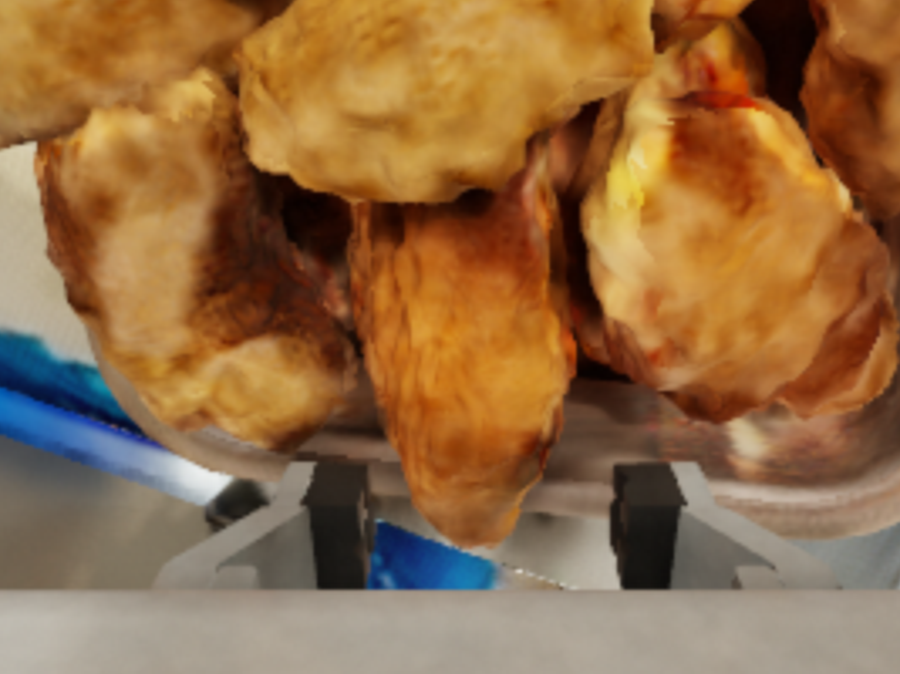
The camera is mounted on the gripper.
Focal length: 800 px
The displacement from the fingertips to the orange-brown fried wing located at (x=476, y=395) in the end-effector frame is 0.3 cm left, 1.3 cm up and 1.4 cm forward.
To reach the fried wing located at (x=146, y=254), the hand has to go left.
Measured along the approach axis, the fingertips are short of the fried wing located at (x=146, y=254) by 1.7 cm.
